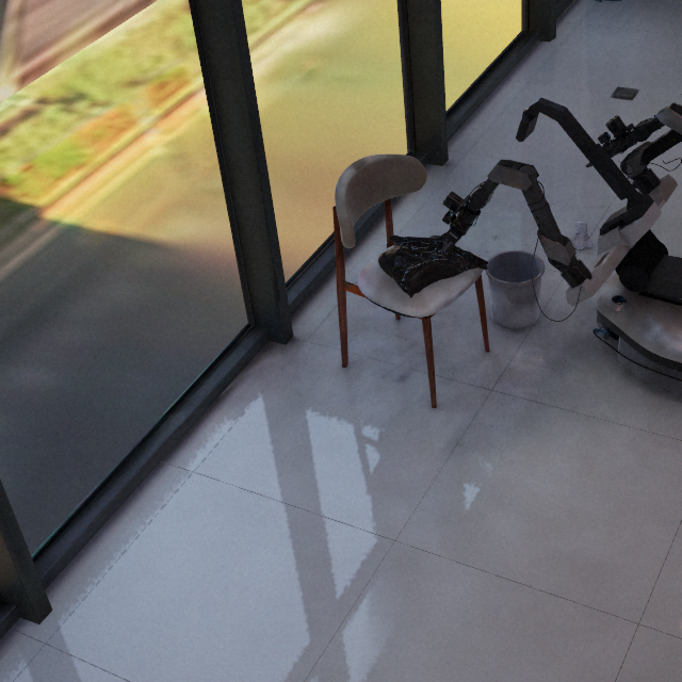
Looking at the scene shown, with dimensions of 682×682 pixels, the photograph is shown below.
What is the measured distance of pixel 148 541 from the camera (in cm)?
377.5

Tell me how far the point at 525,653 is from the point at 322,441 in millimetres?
1129

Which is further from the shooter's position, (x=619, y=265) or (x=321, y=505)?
(x=619, y=265)

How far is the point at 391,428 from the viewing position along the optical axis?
4088 millimetres

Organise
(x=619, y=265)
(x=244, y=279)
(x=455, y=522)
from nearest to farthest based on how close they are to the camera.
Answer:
(x=455, y=522)
(x=619, y=265)
(x=244, y=279)

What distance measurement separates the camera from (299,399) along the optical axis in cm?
426.7

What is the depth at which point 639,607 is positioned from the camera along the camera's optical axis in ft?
11.057

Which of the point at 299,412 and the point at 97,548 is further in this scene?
the point at 299,412

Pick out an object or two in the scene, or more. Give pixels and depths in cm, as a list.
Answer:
- black plastic bag (408, 264): 400.5 cm
- white chair (394, 171): 407.6 cm
- grey trash bin (520, 311): 439.9 cm

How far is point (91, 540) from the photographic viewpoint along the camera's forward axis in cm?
381.0

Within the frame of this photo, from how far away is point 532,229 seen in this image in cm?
500.7

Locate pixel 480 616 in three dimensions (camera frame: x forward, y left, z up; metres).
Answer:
(3.404, -0.416, -0.824)

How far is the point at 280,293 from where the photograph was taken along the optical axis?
14.450ft

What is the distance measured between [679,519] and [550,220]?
1.062 meters

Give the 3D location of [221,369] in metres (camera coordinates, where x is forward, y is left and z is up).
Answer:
(4.365, 0.460, -0.108)

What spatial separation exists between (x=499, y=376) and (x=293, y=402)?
77.4cm

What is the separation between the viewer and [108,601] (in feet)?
11.785

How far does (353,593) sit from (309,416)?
848 mm
